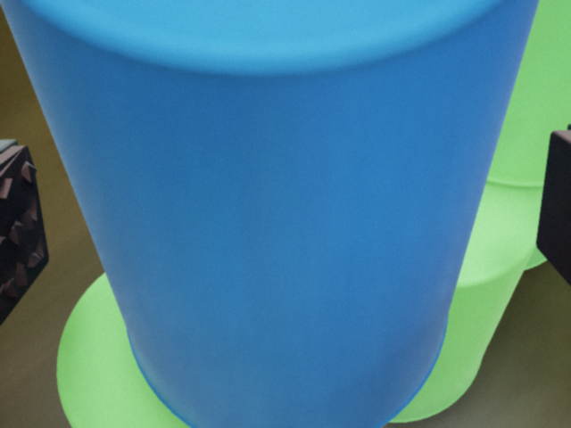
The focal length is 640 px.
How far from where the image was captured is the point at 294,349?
0.069 meters

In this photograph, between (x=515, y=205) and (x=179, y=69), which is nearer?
(x=179, y=69)

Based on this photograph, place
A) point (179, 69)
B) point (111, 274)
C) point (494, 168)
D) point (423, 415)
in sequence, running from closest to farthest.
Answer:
point (179, 69) < point (111, 274) < point (494, 168) < point (423, 415)

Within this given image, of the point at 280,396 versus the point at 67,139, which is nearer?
the point at 67,139

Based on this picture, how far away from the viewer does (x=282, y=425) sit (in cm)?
9.1

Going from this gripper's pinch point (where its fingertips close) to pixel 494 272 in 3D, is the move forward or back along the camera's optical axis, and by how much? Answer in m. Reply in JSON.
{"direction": "forward", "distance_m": 0.021}

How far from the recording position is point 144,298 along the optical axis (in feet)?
0.226

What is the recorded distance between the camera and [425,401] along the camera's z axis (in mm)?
175

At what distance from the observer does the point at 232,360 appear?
7.3 cm

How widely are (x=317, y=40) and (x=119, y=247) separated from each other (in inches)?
1.34

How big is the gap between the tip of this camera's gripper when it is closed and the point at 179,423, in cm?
4.3

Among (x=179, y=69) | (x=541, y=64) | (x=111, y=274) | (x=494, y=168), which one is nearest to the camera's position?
(x=179, y=69)

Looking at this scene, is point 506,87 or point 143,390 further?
point 143,390

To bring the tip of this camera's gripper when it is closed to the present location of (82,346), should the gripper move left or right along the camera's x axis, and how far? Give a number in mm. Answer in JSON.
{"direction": "left", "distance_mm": 38}

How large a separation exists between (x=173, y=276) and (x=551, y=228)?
2.43 inches

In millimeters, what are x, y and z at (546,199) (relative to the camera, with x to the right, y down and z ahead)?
(40, -2, 97)

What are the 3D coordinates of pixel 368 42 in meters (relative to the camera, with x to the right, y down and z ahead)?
(0.005, -0.010, 0.036)

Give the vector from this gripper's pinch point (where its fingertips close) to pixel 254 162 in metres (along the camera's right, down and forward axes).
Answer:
(-0.003, -0.001, -0.056)

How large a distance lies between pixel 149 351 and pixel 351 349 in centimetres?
3.1

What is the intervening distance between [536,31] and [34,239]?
83 mm

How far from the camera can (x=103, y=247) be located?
6.8 centimetres

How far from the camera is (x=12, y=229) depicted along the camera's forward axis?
0.087 meters

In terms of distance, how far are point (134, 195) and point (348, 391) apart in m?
0.046

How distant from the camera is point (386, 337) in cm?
7.4

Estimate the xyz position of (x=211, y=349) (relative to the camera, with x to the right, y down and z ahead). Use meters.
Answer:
(-0.008, 0.015, 0.072)

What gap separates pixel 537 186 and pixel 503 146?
0.014 m

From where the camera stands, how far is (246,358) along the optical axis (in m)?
0.071
